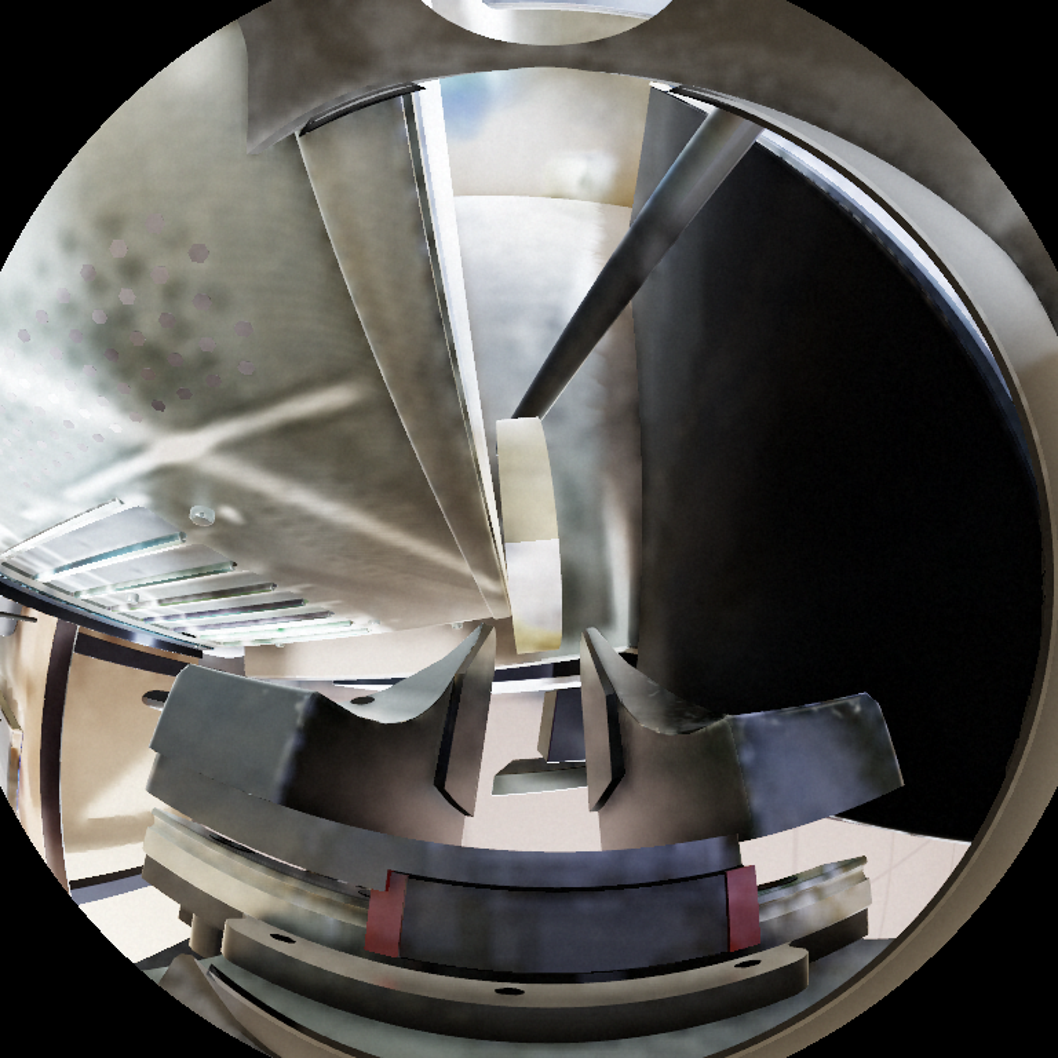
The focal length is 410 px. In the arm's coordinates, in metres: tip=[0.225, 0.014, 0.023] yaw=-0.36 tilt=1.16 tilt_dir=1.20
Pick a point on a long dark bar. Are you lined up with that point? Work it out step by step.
Long dark bar: at (655, 239)
Going straight down, the gripper lands at: (535, 631)
Error right in the image: about 0.026 m
Error up in the image: about 0.073 m
Image right, in the arm's axes = (cos(yaw), sin(yaw)) = (cos(-0.36), sin(-0.36)) = (0.936, -0.352)
Image up, in the arm's axes = (-sin(yaw), cos(yaw)) = (0.352, 0.936)
Move = error right * image right + error up * image up = 0.026 * (0.936, -0.352) + 0.073 * (0.352, 0.936) = (0.050, 0.059) m
Goal = tip + move = (0.225, 0.014) + (0.050, 0.059) = (0.275, 0.073) m
Length of the move = sqrt(0.050^2 + 0.059^2) = 0.077 m
Lined up (within 0.02 m)? 0.077 >= 0.02, so no
